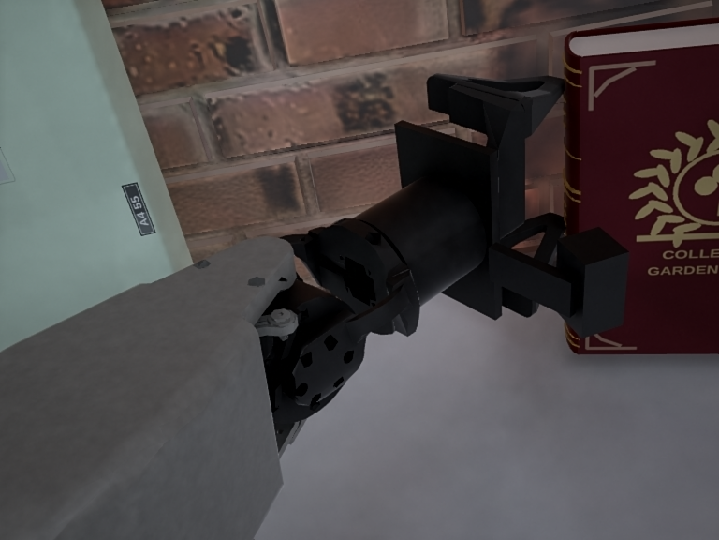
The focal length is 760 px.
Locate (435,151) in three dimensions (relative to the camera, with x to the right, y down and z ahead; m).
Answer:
(0.039, -0.061, 0.390)

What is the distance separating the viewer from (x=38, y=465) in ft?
0.752

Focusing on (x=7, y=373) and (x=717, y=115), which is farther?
(x=717, y=115)

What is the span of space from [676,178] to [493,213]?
125 mm

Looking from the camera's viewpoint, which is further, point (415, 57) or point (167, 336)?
point (415, 57)

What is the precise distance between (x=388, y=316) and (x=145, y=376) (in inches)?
4.55

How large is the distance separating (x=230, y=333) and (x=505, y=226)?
17.4cm

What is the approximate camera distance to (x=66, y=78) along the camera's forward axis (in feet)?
1.420

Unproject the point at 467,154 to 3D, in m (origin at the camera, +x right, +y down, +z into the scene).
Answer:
(0.053, -0.057, 0.374)

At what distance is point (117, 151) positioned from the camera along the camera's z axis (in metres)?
0.463

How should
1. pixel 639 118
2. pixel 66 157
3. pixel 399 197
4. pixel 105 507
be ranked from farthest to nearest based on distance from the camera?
pixel 66 157 → pixel 639 118 → pixel 399 197 → pixel 105 507

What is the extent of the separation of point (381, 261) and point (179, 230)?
0.240 metres

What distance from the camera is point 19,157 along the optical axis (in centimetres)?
45.6

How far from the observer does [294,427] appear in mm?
355

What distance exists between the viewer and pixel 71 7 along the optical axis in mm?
411

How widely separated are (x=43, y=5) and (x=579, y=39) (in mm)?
295

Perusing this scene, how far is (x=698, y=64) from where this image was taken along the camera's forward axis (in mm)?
393

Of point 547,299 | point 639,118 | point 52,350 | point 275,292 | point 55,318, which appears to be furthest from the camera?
point 55,318

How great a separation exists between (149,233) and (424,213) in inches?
8.27

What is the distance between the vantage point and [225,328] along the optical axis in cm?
28.2

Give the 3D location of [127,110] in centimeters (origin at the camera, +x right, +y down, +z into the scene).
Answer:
(-14.3, -9.9, 47.0)

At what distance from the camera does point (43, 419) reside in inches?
9.66

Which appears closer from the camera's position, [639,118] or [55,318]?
[639,118]
